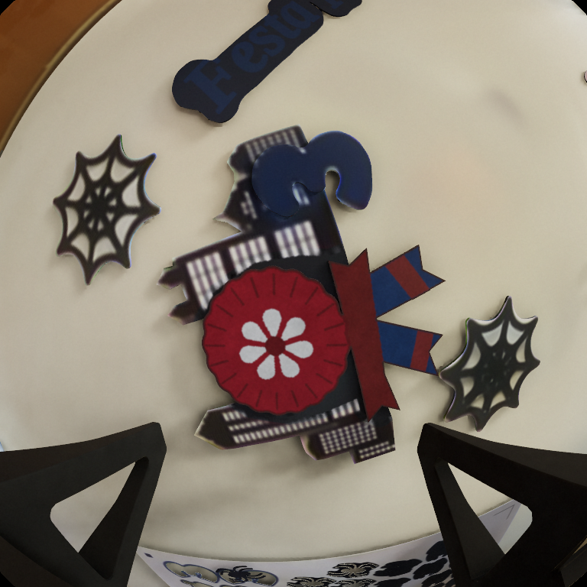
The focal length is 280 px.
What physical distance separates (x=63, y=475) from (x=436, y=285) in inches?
5.00

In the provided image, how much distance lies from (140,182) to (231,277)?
5.3 centimetres

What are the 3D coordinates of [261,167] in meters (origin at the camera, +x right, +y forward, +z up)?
(-0.011, 0.089, 0.044)

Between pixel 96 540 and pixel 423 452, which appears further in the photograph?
pixel 423 452

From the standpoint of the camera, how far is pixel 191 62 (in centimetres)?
8.3

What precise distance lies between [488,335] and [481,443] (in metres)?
0.06

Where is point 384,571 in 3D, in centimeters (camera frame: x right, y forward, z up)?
(6.6, 12.3, -20.2)

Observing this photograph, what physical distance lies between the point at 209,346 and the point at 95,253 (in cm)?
6.2

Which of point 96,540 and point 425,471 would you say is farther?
point 425,471

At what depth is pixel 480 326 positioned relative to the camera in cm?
9.7

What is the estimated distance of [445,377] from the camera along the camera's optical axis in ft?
0.33

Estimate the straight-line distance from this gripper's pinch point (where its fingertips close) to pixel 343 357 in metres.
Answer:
0.04

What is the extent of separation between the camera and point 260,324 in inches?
3.79

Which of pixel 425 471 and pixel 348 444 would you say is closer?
pixel 425 471

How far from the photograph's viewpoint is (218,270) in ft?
0.31

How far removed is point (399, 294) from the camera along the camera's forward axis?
3.74 inches

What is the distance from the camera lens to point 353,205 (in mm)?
91

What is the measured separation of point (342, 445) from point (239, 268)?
0.268 feet

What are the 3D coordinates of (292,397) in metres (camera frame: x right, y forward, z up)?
(0.000, 0.099, -0.039)

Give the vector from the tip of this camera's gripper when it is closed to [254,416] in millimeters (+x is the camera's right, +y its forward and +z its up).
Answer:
(-14, 11, 7)

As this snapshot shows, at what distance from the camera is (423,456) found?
0.276ft

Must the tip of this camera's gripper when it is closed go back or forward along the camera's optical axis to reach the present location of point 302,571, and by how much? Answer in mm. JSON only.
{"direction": "forward", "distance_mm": 30}

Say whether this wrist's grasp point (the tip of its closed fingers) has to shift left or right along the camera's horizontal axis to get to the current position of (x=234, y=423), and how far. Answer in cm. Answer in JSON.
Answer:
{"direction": "left", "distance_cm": 2.3}

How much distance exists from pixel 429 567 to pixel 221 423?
0.22 meters

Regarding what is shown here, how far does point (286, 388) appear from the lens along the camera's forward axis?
9.9 cm
